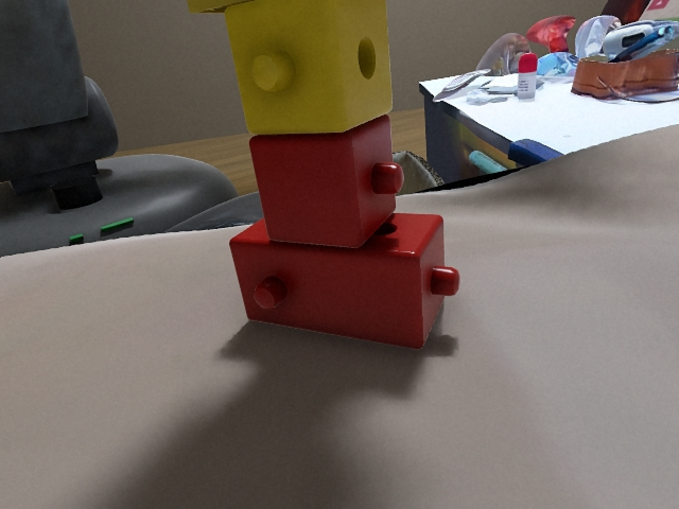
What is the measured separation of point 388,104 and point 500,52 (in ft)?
3.792

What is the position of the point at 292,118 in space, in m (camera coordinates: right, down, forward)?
(-0.013, -0.039, 0.123)

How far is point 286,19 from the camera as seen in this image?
0.112 metres

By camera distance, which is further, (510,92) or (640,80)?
(510,92)

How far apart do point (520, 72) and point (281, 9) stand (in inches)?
35.41

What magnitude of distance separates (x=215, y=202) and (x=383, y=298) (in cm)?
61.7

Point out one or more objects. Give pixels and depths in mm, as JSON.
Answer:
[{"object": "bottle", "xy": [523, 67], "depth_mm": 861}, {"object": "red rectangular block", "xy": [372, 288], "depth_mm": 137}, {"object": "yellow cube block", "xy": [328, 57], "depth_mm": 111}]

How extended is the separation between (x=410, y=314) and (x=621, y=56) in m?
0.877

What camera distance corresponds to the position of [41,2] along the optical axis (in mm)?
573

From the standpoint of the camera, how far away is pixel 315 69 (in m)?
0.114

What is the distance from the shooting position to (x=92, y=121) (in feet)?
2.339

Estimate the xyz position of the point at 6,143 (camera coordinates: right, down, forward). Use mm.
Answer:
(-495, -165, 650)

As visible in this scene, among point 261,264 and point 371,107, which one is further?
point 261,264

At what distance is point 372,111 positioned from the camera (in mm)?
130

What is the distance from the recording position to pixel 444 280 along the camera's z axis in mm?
141

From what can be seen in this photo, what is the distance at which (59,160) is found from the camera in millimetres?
717

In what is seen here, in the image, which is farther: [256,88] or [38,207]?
[38,207]

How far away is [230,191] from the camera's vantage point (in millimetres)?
763
